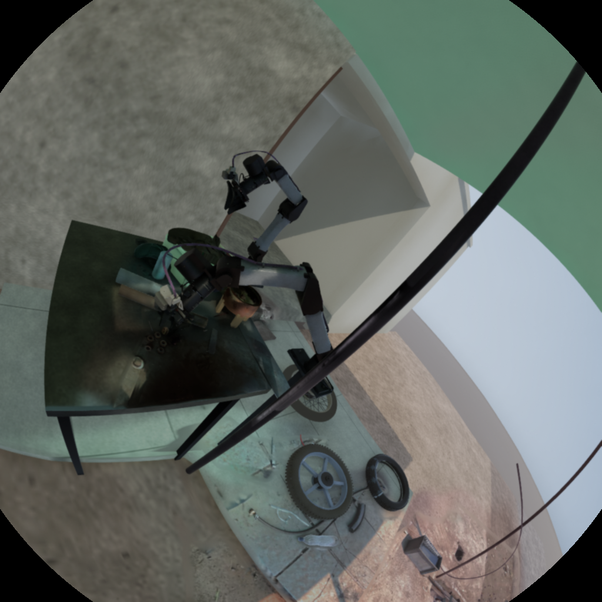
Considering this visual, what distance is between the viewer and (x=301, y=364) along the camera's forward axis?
3.102ft

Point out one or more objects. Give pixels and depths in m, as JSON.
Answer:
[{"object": "spoked motorcycle wheel", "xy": [315, 418], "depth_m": 1.889}, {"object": "dark metal pole", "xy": [511, 175], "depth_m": 0.357}]

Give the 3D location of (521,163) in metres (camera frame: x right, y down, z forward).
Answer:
(0.479, -0.299, 0.338)

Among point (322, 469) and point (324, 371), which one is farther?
point (322, 469)

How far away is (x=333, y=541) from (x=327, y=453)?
0.71m

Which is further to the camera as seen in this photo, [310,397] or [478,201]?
[310,397]

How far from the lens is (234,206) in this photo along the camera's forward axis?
92.0cm

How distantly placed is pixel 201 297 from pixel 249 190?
503 mm

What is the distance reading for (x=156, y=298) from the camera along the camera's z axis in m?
0.52

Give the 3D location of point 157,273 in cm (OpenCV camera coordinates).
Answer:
(-49.7, -9.7, 77.2)

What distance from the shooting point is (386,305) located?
1.740 feet

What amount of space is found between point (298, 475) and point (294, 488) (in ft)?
0.36

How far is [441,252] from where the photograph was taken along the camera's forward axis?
1.509ft

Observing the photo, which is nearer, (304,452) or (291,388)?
(291,388)

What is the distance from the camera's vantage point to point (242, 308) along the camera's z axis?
84.0 centimetres

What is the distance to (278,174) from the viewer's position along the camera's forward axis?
0.90m

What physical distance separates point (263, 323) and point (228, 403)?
69.79 inches

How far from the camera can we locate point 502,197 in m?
0.38
